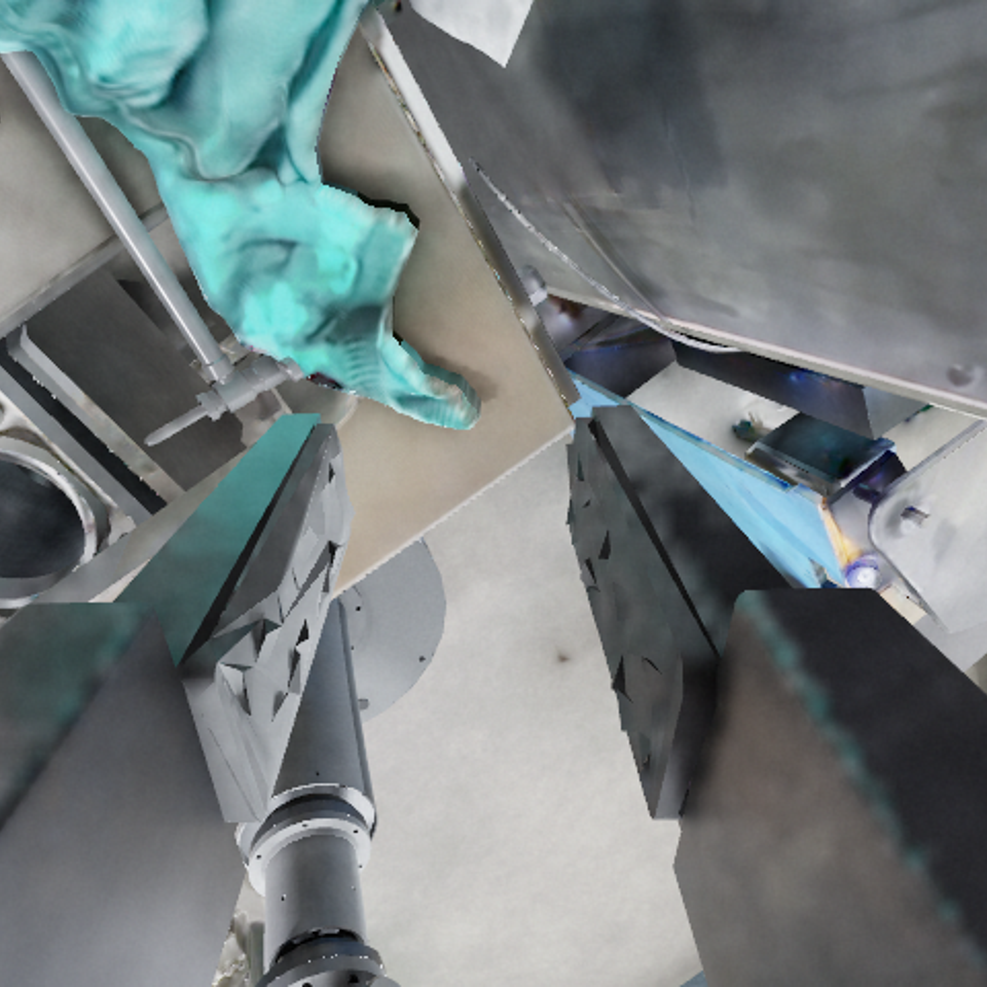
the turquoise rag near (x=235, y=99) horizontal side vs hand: left
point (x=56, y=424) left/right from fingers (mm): left 213
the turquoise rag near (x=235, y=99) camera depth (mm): 196
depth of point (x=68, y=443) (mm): 319
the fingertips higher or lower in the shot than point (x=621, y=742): higher
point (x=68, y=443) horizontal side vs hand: left
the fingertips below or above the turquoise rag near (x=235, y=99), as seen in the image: below
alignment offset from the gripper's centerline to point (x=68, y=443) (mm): left 206 and down 98
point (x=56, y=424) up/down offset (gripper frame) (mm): down 89
